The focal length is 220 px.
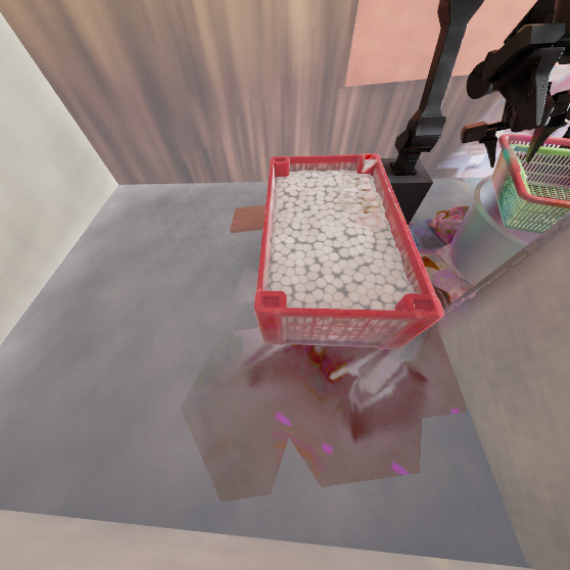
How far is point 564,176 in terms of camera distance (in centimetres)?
57.5

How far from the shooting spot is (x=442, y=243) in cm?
77.8

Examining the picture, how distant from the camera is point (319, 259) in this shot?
1.298ft

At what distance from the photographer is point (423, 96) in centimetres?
56.1

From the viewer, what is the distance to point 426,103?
551mm

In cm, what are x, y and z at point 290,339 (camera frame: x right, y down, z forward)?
(1.3, 9.8, 41.4)

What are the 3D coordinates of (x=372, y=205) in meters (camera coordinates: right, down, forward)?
(0.183, -0.164, 0.464)

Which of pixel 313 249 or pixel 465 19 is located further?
pixel 465 19

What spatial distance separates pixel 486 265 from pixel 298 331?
56.0 centimetres

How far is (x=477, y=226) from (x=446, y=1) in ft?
1.569

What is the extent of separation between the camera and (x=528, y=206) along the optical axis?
46.0 centimetres

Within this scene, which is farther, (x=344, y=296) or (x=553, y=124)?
(x=553, y=124)

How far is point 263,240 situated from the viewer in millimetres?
379

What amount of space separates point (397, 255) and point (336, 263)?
106 millimetres

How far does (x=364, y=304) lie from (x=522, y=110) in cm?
31.8

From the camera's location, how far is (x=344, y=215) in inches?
17.89
